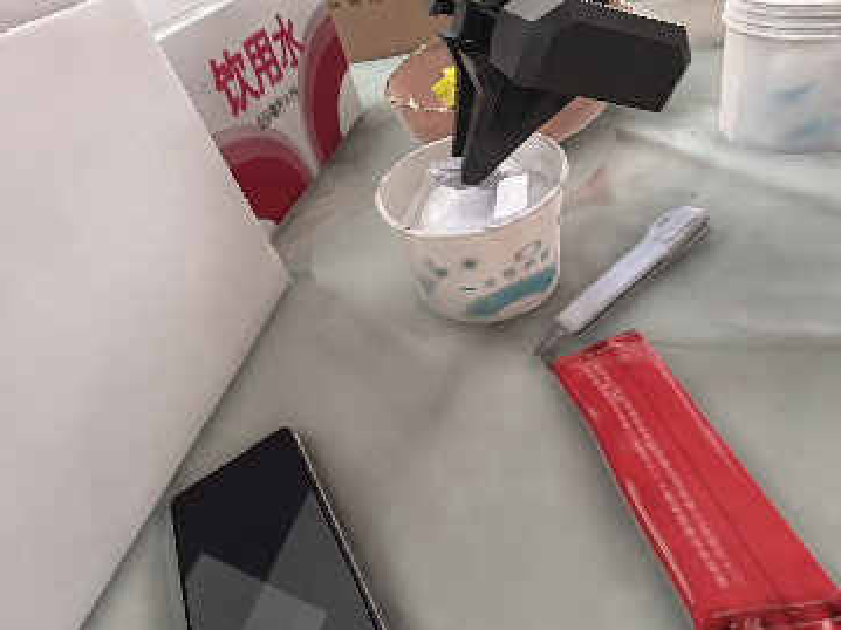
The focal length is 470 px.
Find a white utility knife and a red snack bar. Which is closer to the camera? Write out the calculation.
White utility knife: pixel (678, 221), depth ~ 28.8 cm
Red snack bar: pixel (767, 567), depth ~ 15.5 cm
Compare the depths: 15.5 < 28.8
Closer: red snack bar
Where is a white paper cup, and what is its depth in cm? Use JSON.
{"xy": [488, 261], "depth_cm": 25.3}
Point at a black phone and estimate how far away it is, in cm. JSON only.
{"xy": [289, 614], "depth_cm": 18.8}
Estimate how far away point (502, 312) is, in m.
0.283
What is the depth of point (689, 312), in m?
0.253
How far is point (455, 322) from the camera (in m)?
0.299
